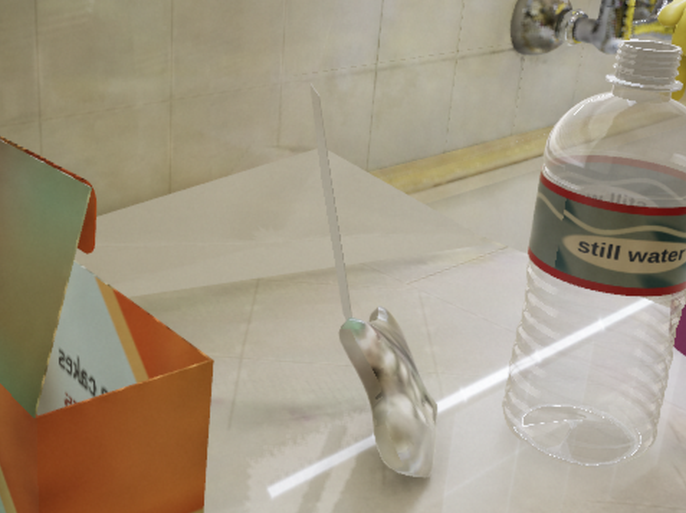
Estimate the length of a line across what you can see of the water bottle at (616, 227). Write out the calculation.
Actual size ≈ 17.4 cm
Endpoints: (569, 465), (644, 90)
Size in pixels = √((644 - 569)² + (465 - 90)²) = 382 px
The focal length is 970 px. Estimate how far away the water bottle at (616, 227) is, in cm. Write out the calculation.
Distance = focal length · actual size / size in pixels = 970 · 17.4 / 382 = 44.2 cm
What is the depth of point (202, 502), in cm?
30.0
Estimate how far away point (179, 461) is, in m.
0.287
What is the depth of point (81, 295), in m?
0.341
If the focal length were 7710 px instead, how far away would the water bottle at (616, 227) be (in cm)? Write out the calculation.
Distance = focal length · actual size / size in pixels = 7710 · 17.4 / 382 = 351.2 cm
